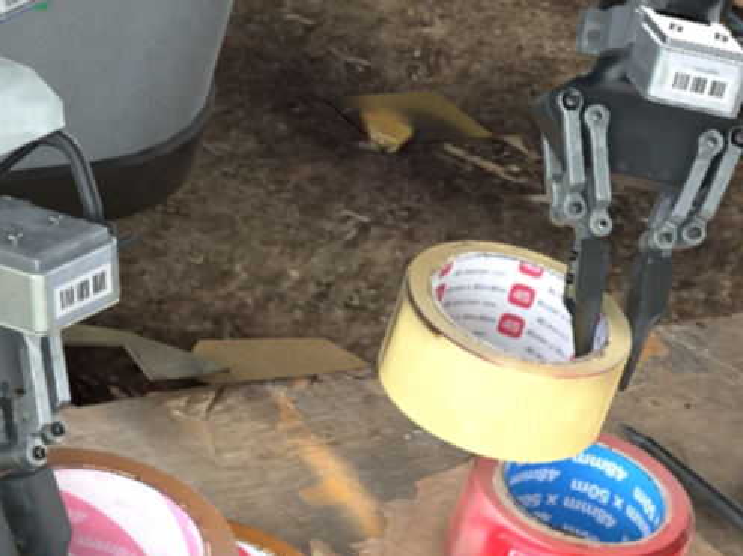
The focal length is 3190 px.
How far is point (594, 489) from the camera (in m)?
1.441
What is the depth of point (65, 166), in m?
1.891
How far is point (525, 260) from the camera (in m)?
1.387
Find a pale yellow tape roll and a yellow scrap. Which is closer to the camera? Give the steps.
Pale yellow tape roll: pixel (482, 380), depth ≈ 131.6 cm
Yellow scrap: pixel (390, 111), depth ≈ 231.3 cm
Compare the depths: 131.6 < 231.3
Answer: pale yellow tape roll
